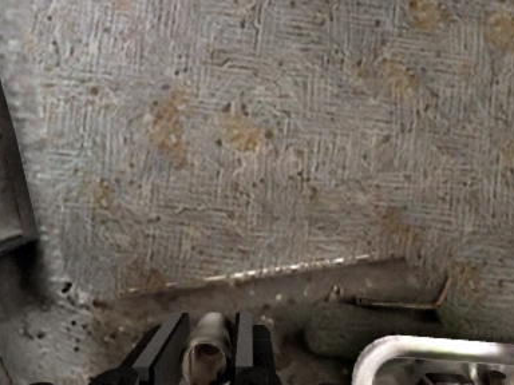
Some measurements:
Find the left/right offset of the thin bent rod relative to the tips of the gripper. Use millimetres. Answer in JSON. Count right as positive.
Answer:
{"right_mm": 170}
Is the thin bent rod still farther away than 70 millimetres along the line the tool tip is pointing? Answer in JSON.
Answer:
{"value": true}
